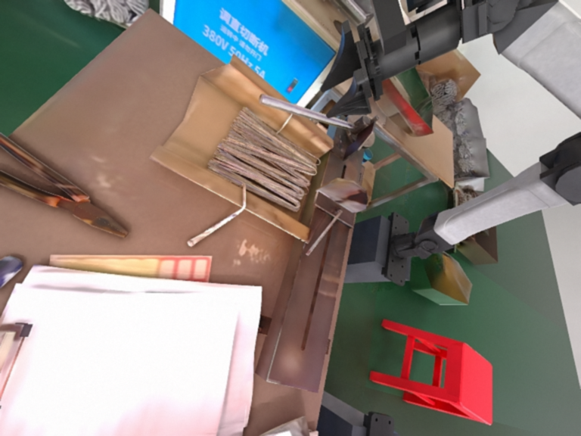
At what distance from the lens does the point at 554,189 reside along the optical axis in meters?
0.347

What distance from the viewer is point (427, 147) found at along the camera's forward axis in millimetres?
1183

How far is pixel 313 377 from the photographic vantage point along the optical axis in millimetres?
388

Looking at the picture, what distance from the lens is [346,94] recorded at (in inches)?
14.98

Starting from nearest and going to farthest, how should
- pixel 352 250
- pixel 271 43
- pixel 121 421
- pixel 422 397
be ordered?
pixel 121 421 → pixel 352 250 → pixel 271 43 → pixel 422 397

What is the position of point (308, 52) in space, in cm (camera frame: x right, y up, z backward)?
(7.0, 65.1, -92.3)

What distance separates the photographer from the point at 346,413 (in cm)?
53.0

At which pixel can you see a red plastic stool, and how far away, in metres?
(468, 385), 1.026 metres

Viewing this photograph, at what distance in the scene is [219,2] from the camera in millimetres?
865

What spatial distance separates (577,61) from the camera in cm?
26.7

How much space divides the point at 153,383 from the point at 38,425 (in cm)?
10.8

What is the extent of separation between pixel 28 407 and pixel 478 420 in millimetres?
1566

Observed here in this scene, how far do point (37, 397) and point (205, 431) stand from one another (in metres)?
0.201

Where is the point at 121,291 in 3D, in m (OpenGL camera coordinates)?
(-0.228, -0.100, -0.316)

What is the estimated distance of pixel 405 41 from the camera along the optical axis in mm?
278

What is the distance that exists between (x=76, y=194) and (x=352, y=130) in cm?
52.2

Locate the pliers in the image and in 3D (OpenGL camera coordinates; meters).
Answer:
(75, 192), at (-0.292, 0.034, -0.318)

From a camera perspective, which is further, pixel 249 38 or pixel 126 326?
pixel 249 38

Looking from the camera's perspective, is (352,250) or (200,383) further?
(352,250)
